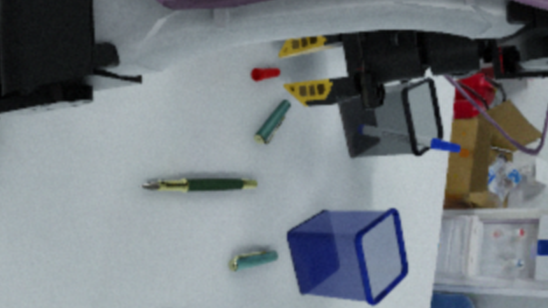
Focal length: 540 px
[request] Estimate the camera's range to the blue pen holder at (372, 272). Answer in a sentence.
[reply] It's 24.8 inches away.
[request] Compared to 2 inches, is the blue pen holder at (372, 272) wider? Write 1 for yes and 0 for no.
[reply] 1
